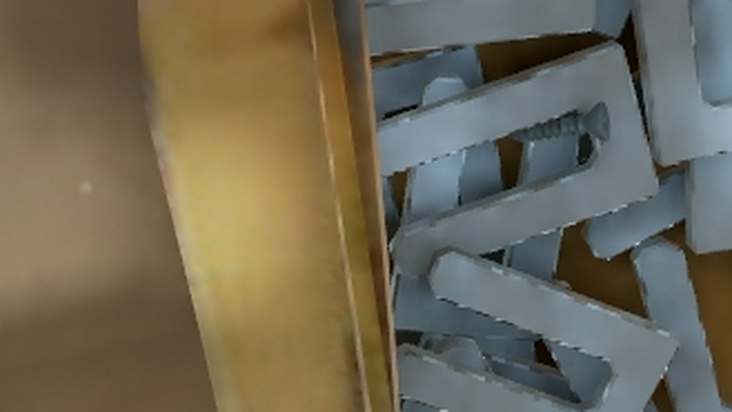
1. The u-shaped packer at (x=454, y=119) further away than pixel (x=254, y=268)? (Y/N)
Y
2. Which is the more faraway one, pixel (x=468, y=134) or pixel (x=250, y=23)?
pixel (x=468, y=134)
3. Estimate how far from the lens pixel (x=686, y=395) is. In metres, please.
0.301 m
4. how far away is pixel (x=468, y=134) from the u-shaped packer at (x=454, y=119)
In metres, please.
0.004 m
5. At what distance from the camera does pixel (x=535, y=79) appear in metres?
0.265 m
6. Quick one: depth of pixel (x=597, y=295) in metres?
0.297 m
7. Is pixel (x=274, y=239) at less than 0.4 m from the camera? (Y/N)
Y
